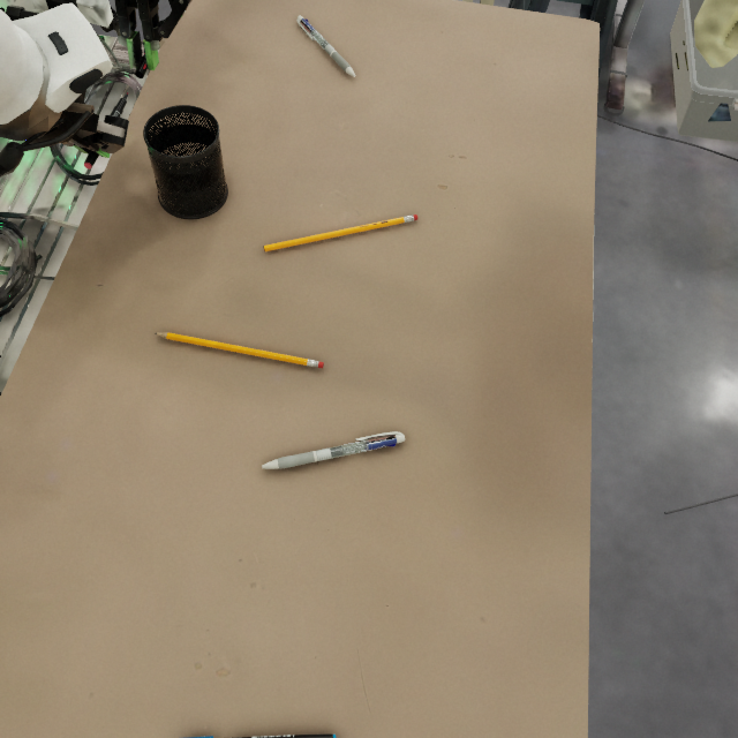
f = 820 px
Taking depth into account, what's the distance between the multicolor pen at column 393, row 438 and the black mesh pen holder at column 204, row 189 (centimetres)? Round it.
36 cm
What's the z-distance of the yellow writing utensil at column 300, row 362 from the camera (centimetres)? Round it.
86 cm
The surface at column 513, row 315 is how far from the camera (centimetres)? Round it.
91 cm
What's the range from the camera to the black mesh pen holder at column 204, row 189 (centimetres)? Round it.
93 cm
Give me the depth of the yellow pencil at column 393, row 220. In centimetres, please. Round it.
97 cm
